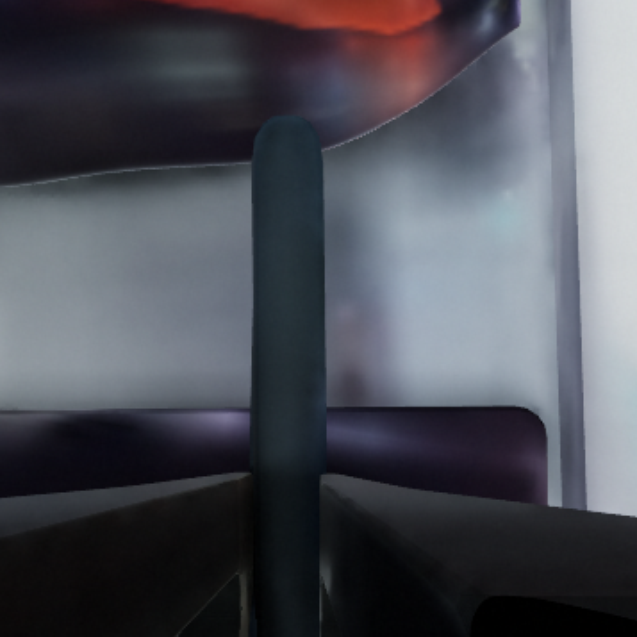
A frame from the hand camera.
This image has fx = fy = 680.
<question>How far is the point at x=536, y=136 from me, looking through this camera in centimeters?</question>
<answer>roughly 16.2 cm</answer>
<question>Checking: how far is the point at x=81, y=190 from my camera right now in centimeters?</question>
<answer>roughly 16.4 cm</answer>
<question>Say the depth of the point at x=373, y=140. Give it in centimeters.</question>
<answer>roughly 16.3 cm</answer>
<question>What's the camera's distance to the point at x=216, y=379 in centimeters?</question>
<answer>roughly 16.6 cm</answer>
